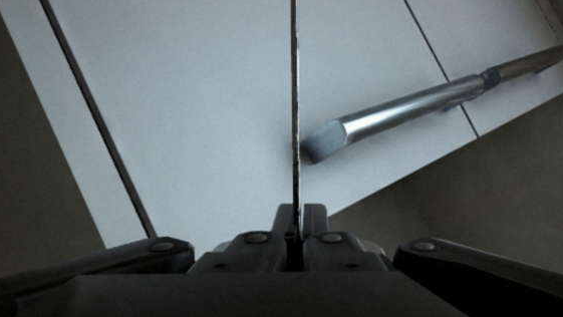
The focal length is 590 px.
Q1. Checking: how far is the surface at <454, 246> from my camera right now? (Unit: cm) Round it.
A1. 12 centimeters.

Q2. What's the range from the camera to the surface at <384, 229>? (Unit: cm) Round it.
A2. 86 centimeters.

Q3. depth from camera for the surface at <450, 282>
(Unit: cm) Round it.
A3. 11 centimeters.

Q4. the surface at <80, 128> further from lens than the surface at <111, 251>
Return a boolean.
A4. True

